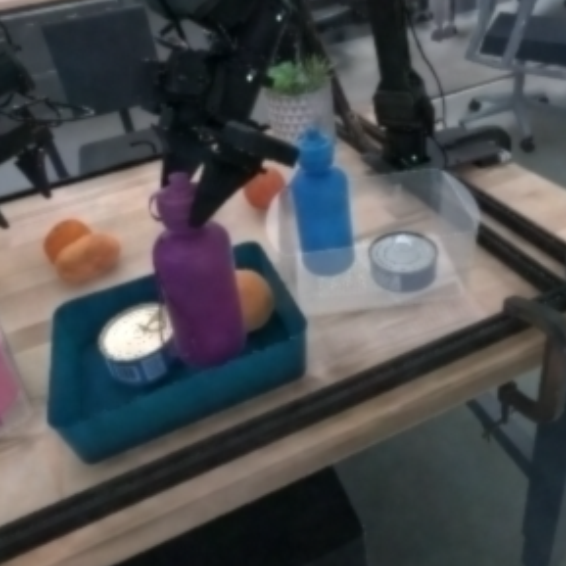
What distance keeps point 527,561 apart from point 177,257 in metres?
1.102

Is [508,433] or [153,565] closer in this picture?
[153,565]

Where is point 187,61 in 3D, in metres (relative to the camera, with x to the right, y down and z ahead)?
(-0.071, -0.166, 0.350)

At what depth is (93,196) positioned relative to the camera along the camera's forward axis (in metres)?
0.969

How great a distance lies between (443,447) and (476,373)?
3.152ft

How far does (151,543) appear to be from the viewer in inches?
19.65

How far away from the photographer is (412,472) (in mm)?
1384

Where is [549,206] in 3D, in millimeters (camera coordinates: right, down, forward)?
(388, -121, 729)

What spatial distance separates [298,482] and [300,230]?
45.7cm

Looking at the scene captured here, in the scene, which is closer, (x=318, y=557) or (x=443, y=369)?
(x=443, y=369)

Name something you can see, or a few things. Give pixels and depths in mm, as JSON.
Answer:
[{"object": "blue water bottle", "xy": [330, 198], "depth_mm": 596}, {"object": "purple bottle", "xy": [190, 281], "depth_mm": 458}]

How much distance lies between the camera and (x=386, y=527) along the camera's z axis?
130.0 cm

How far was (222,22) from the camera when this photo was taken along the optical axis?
357 mm

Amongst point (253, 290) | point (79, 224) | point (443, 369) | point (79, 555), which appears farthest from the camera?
point (79, 224)

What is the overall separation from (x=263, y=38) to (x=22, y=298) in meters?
0.549

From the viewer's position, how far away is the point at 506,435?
41.30 inches

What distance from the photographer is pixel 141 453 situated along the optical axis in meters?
0.529

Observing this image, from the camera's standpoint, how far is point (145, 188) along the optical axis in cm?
96.2
